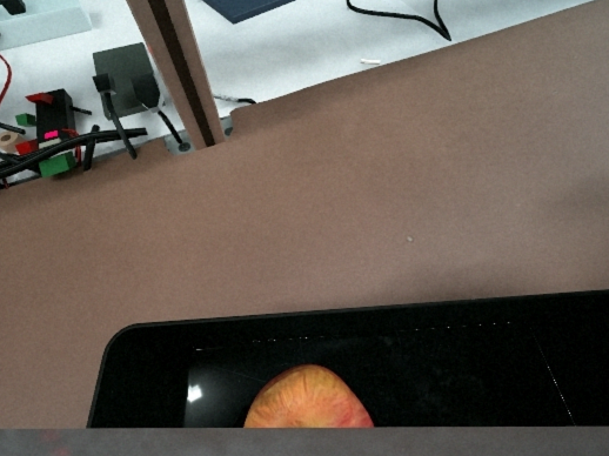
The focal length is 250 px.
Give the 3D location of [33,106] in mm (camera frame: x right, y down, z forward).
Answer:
(-392, -173, 356)

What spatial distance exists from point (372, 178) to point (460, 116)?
0.574ft

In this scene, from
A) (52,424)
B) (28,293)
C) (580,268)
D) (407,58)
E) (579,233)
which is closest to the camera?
(52,424)

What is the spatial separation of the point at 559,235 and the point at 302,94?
353 millimetres

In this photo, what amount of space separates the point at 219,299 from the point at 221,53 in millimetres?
417

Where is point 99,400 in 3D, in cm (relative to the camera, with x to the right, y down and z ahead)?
(-9.9, 8.3, 11.0)

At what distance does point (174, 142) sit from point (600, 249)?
0.50 m

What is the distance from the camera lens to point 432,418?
0.620ft

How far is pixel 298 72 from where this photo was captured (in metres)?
0.42

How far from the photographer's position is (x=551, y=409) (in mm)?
197

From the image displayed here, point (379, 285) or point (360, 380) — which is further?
point (379, 285)

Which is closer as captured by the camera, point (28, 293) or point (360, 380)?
point (360, 380)

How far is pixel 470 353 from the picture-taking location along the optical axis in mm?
214

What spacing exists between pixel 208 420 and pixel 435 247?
10.31 inches

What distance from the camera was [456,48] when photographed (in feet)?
1.49

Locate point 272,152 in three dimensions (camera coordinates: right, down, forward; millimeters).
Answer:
(-43, -94, 322)

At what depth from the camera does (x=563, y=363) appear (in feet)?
0.66

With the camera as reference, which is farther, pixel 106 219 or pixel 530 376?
pixel 106 219

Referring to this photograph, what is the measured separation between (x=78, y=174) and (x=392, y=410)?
413mm

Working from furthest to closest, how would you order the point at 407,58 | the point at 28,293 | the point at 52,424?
the point at 407,58 > the point at 28,293 > the point at 52,424

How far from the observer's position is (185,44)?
0.22 m

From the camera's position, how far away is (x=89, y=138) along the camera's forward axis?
0.940ft

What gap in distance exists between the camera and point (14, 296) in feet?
0.73
